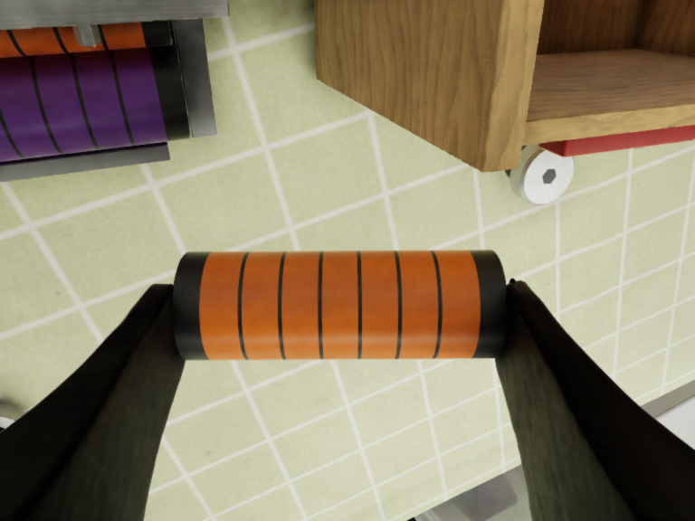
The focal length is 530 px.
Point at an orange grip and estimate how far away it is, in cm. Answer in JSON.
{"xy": [376, 293], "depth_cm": 13.2}
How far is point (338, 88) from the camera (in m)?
0.186
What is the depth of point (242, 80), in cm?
20.2
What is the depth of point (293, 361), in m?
0.273
